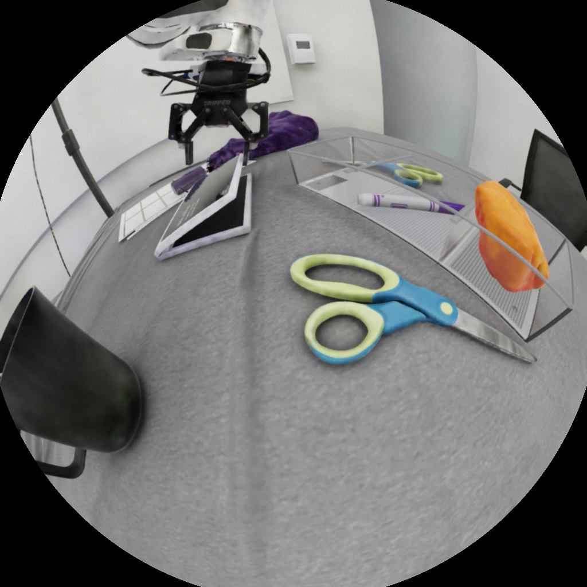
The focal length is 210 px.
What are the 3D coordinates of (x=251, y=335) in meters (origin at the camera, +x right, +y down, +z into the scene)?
(-0.028, 0.028, 0.139)

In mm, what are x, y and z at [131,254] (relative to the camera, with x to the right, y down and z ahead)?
(-244, -59, 251)

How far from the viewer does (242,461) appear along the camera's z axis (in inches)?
3.34

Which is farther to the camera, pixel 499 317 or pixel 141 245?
pixel 141 245

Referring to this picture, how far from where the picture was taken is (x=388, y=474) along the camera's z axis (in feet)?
0.238

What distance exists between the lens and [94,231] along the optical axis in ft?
1.731

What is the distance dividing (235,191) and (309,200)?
3.86 inches

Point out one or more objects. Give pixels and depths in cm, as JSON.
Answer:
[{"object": "black white box", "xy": [218, 204], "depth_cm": 18.2}, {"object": "black mug", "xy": [96, 418], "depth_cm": 6.5}, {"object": "clear case", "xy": [504, 286], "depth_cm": 9.4}, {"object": "white label sheets", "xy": [155, 198], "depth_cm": 39.1}]

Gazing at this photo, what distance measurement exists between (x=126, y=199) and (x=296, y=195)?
2.206ft

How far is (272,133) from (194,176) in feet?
0.691

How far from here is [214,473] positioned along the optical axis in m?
0.084

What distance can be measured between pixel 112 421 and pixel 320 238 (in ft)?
0.716

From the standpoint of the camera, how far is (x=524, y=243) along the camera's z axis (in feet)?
0.227

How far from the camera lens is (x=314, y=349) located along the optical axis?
0.114 metres

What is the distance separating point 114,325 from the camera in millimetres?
168

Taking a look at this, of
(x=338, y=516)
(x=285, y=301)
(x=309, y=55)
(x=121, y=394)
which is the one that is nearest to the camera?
(x=338, y=516)

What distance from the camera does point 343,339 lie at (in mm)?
126

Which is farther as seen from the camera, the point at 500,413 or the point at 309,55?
the point at 309,55
